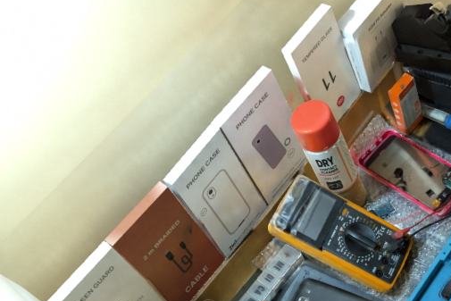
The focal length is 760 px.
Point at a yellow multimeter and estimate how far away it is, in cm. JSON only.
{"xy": [370, 252], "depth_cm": 99.6}
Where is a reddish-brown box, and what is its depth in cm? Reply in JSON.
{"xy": [151, 237], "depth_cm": 90.4}
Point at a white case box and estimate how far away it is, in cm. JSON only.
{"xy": [219, 194], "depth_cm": 96.5}
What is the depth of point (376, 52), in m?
1.092
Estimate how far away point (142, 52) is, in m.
0.859
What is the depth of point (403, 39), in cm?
110.3
